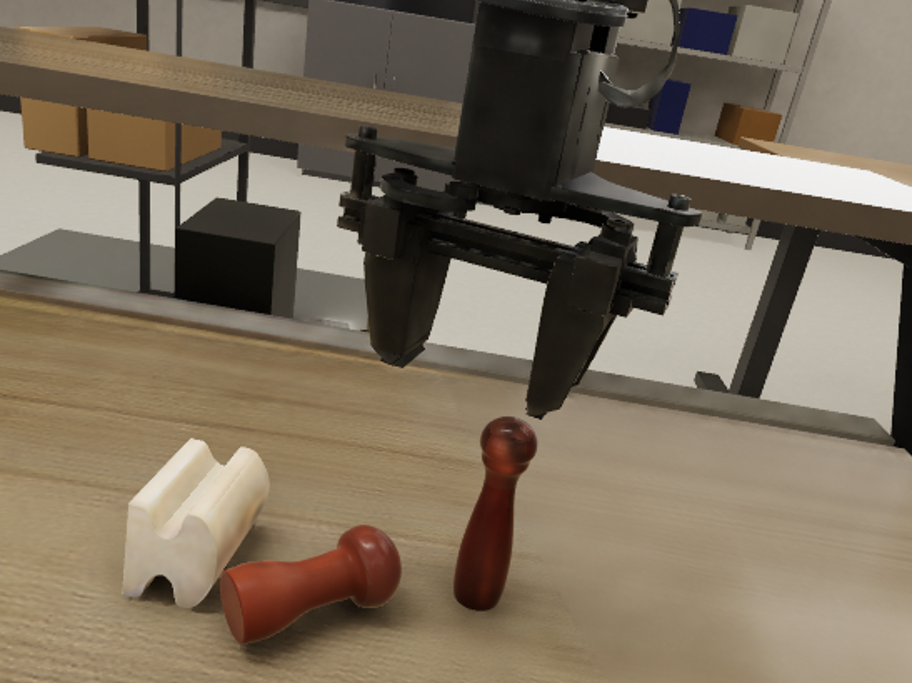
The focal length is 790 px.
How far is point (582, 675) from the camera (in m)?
0.259
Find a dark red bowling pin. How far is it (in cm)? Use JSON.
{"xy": [502, 468], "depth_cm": 25.4}
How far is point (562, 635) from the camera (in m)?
0.275
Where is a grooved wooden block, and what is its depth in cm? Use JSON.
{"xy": [189, 548], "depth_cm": 25.2}
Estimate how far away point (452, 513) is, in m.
0.332
